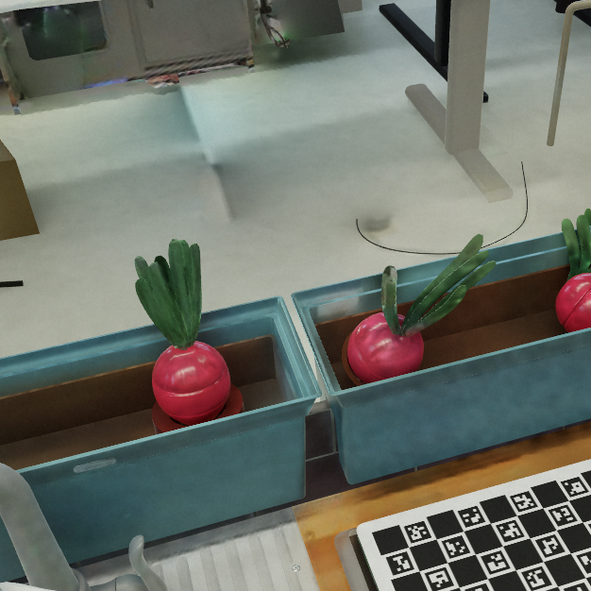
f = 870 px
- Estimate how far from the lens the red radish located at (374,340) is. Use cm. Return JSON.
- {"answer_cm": 55.0}
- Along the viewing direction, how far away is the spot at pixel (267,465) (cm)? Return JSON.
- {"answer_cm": 56.9}
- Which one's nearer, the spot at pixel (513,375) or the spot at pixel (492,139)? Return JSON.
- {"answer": "spot at pixel (513,375)"}
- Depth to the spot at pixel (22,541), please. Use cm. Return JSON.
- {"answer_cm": 48.8}
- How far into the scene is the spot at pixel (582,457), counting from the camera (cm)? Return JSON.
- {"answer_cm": 67.6}
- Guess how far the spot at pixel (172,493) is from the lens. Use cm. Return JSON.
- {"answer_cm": 56.0}
